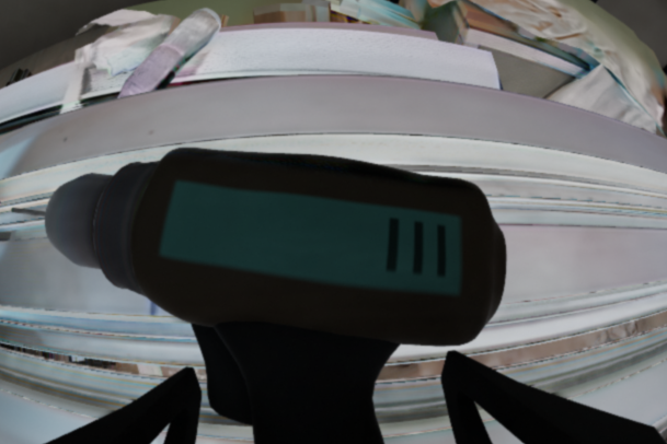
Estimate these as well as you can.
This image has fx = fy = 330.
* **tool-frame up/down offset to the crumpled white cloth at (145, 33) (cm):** up 20
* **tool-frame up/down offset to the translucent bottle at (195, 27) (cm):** up 19
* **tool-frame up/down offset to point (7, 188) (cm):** up 7
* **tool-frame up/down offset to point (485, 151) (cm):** up 7
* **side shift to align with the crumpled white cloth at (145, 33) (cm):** left 19
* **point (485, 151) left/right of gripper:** right
